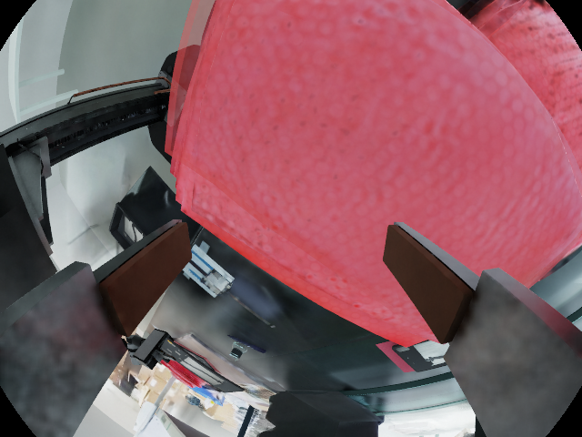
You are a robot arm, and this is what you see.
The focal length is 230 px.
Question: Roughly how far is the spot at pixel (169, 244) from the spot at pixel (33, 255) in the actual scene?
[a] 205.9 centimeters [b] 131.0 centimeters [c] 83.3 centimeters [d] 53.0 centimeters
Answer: d

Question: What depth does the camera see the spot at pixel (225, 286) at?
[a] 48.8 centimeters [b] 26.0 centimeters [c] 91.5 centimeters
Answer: a

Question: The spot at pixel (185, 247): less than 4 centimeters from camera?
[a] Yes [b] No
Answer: b

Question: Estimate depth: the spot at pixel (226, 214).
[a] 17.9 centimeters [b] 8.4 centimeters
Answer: a

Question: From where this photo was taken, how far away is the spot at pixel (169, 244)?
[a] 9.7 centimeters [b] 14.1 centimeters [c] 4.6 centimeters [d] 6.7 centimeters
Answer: d

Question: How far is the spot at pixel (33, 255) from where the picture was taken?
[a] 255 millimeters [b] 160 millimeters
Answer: a

